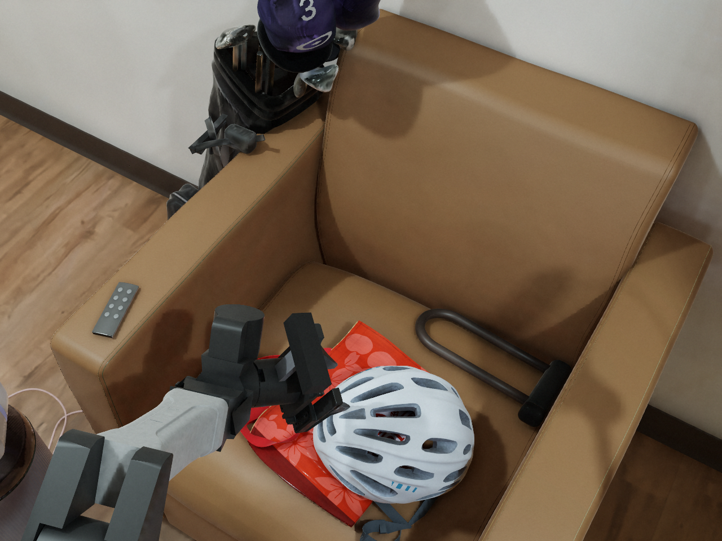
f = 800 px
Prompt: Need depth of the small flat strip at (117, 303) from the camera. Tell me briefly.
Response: Depth: 1.17 metres.

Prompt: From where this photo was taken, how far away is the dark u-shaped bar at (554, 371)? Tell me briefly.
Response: I'd estimate 1.39 metres.

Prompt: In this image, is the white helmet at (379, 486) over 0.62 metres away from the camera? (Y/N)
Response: Y

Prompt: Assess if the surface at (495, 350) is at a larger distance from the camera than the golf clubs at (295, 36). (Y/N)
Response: Y

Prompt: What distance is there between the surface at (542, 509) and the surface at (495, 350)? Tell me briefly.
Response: My estimate is 0.47 metres.

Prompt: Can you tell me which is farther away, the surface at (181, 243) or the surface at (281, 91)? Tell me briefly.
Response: I think the surface at (281, 91).

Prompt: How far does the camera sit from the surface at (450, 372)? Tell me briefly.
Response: That's 1.38 metres.

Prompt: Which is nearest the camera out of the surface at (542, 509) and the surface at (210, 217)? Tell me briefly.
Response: Going with the surface at (542, 509).

